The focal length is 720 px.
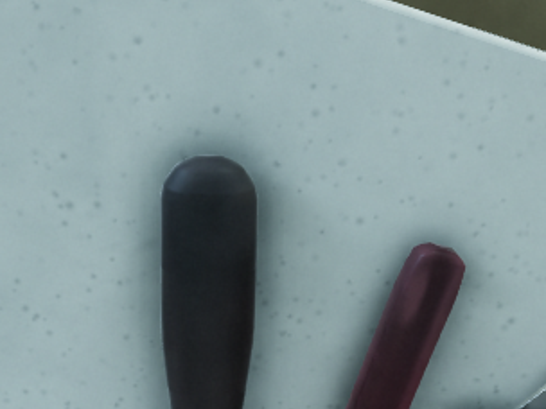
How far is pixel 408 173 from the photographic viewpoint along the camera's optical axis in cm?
22.7

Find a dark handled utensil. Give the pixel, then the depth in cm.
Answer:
(203,226), 20.6 cm

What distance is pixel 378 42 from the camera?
0.211 metres

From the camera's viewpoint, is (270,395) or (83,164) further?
(270,395)

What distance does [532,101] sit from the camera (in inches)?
8.72

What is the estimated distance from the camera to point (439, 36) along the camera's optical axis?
8.34 inches

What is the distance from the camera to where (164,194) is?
0.680 feet

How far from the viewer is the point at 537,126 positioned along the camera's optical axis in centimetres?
22.5

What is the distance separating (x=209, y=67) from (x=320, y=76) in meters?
0.033

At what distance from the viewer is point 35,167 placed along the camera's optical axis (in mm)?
215

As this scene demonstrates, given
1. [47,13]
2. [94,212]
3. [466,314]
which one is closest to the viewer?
[47,13]

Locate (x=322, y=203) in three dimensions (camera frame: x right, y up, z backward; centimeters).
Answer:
(1.5, 0.0, -22.8)

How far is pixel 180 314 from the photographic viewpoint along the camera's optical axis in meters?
0.218

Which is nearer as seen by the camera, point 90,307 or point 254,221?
point 254,221

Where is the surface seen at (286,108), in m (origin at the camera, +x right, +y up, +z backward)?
(0.004, 0.029, -0.215)

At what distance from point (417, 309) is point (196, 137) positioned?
88 mm

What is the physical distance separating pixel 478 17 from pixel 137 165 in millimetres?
250

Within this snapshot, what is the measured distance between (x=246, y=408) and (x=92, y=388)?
5.5 centimetres
